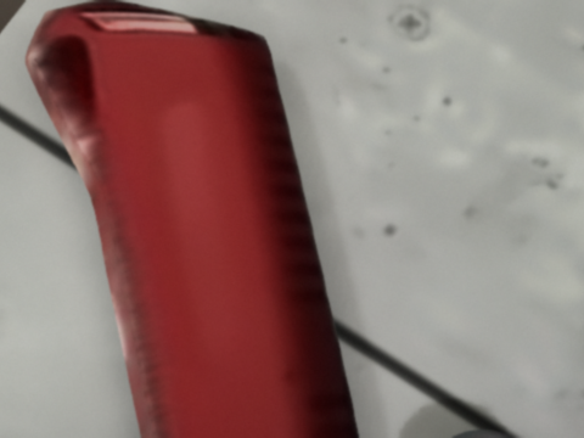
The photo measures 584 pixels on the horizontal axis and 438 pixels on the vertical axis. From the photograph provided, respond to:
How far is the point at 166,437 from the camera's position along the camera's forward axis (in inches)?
14.38

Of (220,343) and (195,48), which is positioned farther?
(195,48)

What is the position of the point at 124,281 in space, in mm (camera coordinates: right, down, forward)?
(-33, 12, 378)

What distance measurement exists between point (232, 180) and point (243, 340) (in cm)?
3.3

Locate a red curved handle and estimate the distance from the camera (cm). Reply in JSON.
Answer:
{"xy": [236, 209], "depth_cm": 37.8}

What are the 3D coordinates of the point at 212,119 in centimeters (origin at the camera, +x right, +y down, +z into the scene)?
(-1.6, -2.0, 38.5)

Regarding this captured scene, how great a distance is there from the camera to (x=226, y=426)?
0.363 m

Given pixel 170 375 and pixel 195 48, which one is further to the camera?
pixel 195 48

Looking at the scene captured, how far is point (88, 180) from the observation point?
1.275ft

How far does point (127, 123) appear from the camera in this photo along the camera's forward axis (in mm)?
385

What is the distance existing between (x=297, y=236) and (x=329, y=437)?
0.135 ft

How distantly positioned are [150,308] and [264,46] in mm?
63

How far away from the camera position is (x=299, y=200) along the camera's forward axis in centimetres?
38.5

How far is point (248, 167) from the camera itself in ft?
1.255

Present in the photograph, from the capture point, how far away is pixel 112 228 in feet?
1.254

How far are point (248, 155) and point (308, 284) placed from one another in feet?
0.095

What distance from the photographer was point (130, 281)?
1.237ft
